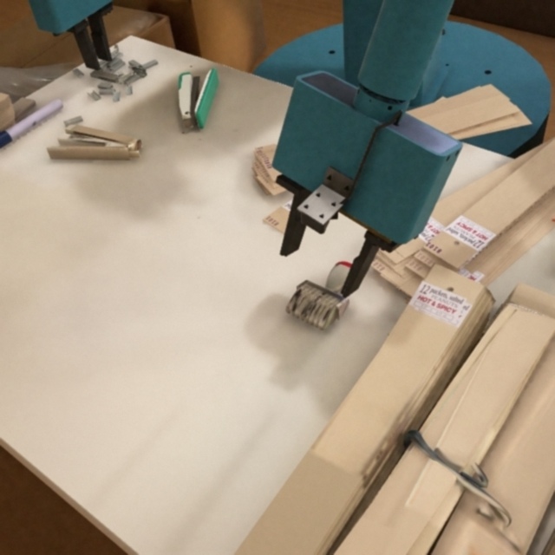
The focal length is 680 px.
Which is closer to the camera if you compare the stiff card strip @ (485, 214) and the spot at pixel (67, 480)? spot at pixel (67, 480)
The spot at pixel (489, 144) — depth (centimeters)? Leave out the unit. 111.5
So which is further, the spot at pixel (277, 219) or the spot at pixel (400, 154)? spot at pixel (277, 219)
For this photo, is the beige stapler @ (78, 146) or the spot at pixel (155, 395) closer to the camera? spot at pixel (155, 395)
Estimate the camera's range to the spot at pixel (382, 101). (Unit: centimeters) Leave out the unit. 52.2
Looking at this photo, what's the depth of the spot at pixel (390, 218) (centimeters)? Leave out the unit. 55.0
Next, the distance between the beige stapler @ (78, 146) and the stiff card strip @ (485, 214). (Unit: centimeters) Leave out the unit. 51.3
